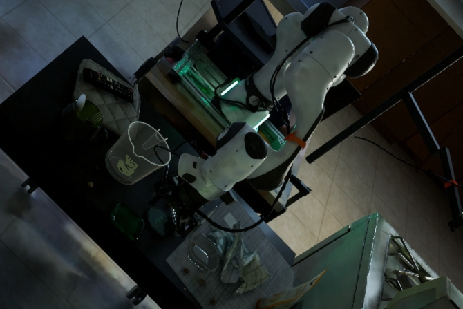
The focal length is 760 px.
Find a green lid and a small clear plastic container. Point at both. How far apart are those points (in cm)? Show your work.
Green lid: at (152, 214), depth ≈ 190.7 cm
Small clear plastic container: at (204, 258), depth ≈ 194.9 cm
Difference across the image ≈ 18.0 cm
Depth difference = 194.9 - 190.7 = 4.2 cm
Distance = √(difference across the image² + depth difference²) = √(18.0² + 4.2²) = 18.5 cm
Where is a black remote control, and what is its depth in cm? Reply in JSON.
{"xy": [110, 84], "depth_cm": 206.4}
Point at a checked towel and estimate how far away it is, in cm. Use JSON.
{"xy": [237, 268], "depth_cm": 191.3}
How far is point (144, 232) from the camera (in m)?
1.858
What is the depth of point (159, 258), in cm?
183.7
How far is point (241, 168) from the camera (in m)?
1.697
